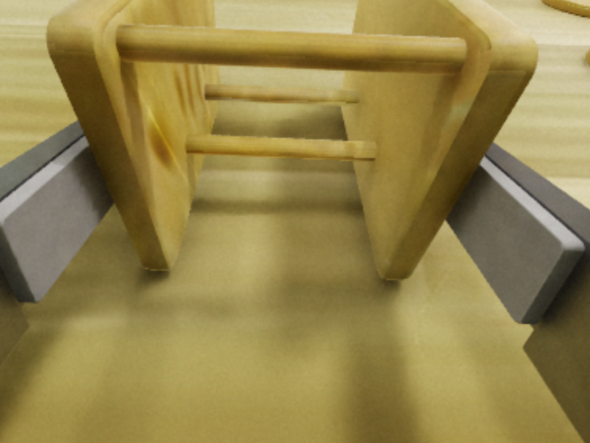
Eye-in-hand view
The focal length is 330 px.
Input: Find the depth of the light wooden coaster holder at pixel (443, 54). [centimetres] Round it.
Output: around 5cm
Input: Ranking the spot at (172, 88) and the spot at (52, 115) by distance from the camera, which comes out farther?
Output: the spot at (52, 115)
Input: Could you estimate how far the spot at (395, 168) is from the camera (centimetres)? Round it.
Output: around 9cm
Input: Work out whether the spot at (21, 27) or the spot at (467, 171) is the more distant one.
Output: the spot at (21, 27)
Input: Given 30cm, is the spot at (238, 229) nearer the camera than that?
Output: yes
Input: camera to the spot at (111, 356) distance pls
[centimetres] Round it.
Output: around 9cm
